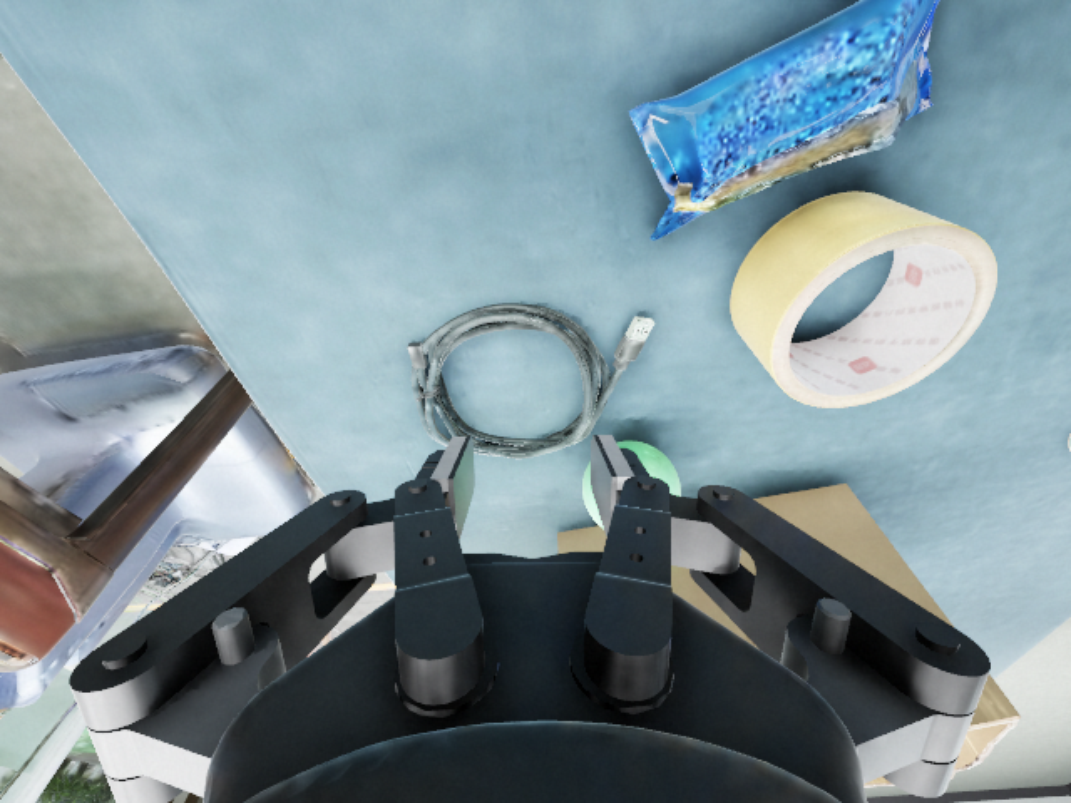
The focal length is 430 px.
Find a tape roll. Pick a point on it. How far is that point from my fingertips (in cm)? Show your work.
Where the fingertips would meet: pixel (532, 466), depth ≈ 15.7 cm
Tape roll: pixel (869, 357), depth ≈ 22.9 cm
Ahead = object depth - fingertip depth = 22.9 - 15.7 = 7.2 cm
Right of the fingertips ≈ 17.7 cm
Down from the fingertips ≈ -4.7 cm
Straight-line distance = √(ahead² + right² + down²) = √(7.2² + 17.7² + (-4.7)²) = 19.7 cm
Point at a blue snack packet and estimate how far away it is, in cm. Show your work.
Position in the image: (839, 114)
Opposite edges: (651, 163), (926, 52)
Size in pixels = √((926 - 651)² + (163 - 52)²) = 297 px
True size ≈ 11.1 cm
Depth = focal length · true size / size in pixels = 430 · 11.1 / 297 = 16.1 cm
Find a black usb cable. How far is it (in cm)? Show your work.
Position in the image: (589, 370)
Opposite edges: (411, 368), (612, 391)
Size in pixels = √((612 - 411)² + (391 - 368)²) = 202 px
True size ≈ 12.3 cm
Depth = focal length · true size / size in pixels = 430 · 12.3 / 202 = 26.2 cm
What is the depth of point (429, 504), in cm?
10.7
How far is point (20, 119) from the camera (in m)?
0.81
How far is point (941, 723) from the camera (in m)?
0.06
